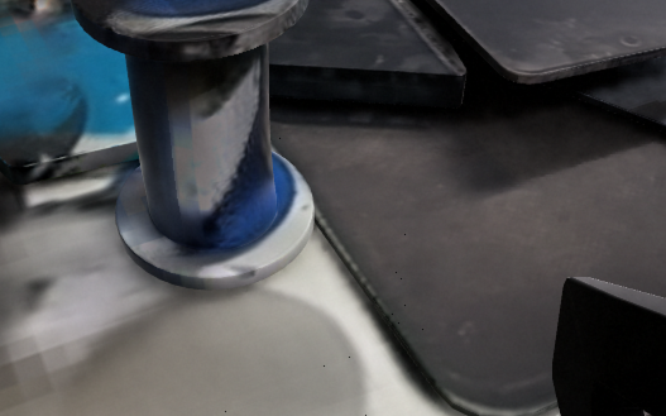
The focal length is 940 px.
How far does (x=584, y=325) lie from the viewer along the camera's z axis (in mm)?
105

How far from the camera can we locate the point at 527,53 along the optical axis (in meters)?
0.22

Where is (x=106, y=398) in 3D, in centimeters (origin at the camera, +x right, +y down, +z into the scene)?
(-4.2, 3.6, 17.3)

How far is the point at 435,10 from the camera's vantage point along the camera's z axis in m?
0.25

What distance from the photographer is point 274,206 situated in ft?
0.67

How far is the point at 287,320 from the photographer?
7.39 inches

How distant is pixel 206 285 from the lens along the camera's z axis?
19.2 cm

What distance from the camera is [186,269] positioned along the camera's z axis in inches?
7.55

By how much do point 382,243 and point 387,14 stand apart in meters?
0.07

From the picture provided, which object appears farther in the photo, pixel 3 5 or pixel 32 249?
pixel 3 5

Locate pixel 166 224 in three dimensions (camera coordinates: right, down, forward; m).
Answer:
(-0.035, 0.003, 0.195)

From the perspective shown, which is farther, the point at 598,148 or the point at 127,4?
the point at 598,148

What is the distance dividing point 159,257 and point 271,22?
0.06 meters

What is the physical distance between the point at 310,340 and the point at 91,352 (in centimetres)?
4.3

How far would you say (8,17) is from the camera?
25.6 centimetres

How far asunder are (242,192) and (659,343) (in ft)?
0.38
